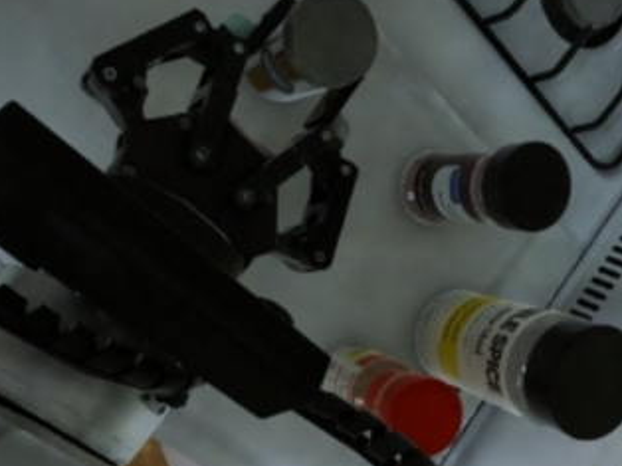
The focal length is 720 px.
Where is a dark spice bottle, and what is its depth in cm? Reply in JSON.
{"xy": [434, 175], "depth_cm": 44.8}
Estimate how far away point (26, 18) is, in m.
0.37
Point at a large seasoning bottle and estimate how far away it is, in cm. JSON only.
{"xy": [472, 357], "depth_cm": 44.1}
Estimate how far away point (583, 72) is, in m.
0.62
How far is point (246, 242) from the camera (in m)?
0.34
